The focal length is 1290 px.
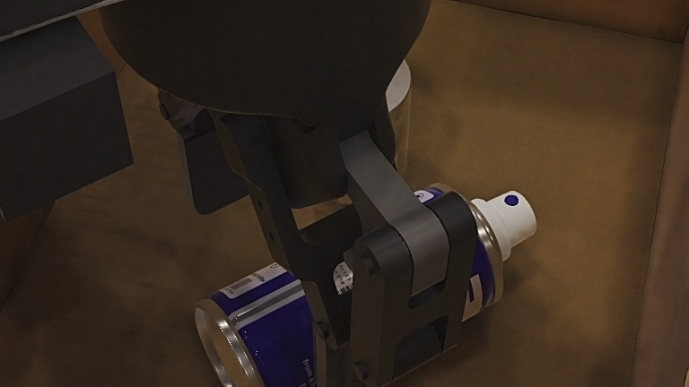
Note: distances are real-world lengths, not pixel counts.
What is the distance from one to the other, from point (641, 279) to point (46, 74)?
28.3 cm

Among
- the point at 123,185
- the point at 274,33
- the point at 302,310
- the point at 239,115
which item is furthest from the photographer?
the point at 123,185

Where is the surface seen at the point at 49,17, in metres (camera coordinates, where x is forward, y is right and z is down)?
(0.215, -0.049, -0.029)

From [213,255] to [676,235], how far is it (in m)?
0.164

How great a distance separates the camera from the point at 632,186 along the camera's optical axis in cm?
47.2

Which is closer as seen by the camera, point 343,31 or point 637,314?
point 343,31

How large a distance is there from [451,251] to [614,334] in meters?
0.175

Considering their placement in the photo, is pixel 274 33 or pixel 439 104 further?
pixel 439 104

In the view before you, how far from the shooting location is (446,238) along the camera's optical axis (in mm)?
274

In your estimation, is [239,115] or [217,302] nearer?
[239,115]

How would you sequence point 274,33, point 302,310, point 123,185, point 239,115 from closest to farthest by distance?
1. point 274,33
2. point 239,115
3. point 302,310
4. point 123,185

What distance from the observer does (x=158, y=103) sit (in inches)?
19.56

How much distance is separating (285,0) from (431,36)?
28.0cm

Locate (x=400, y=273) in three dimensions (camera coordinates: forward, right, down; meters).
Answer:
(0.272, 0.012, 0.017)

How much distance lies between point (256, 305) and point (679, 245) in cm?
12.5

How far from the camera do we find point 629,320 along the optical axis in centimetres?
43.8

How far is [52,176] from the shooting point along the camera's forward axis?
225 millimetres

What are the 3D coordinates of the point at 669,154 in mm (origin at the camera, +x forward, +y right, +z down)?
(462, 116, -14)

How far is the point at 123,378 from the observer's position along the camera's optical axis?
425mm

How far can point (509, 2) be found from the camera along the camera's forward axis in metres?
0.522

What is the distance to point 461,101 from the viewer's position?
497mm

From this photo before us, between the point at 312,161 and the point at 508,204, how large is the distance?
0.519 feet

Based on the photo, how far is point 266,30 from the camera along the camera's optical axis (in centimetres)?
24.8
